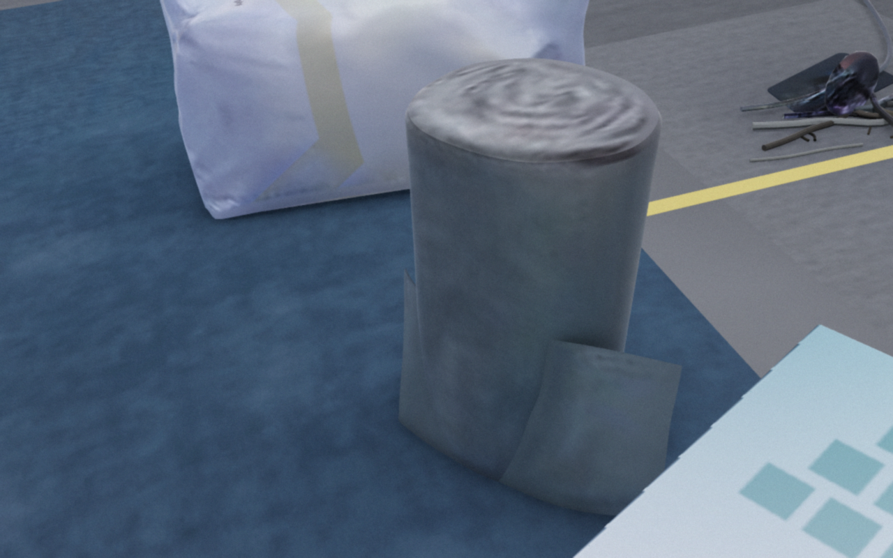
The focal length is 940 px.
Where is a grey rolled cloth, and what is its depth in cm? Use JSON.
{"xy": [513, 278], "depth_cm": 26.8}
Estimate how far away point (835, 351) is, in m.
0.232
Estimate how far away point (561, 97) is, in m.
0.272
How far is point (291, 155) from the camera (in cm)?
44.7
